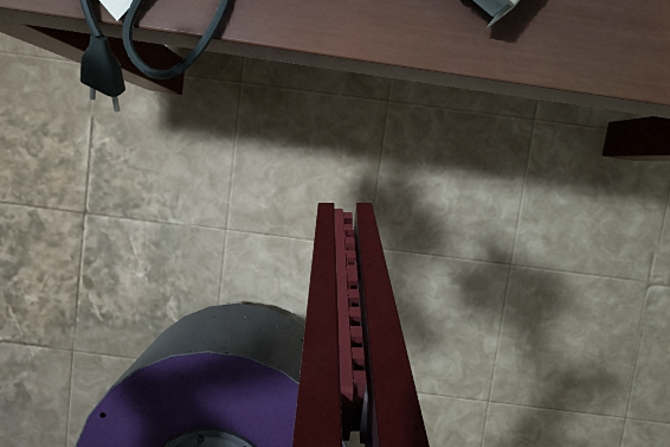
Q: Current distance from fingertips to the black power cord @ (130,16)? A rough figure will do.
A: The black power cord @ (130,16) lies roughly 20 cm from the fingertips.
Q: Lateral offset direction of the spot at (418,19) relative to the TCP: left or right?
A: With respect to the fingers, the spot at (418,19) is located on the right.
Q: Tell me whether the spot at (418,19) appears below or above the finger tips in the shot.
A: The spot at (418,19) appears above the finger tips in the shot.
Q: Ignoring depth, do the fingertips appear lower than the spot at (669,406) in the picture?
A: No.
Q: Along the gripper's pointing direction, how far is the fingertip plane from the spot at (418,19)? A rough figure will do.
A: Depth-wise, along the approach, the spot at (418,19) lies in front of the fingers by 17 cm.
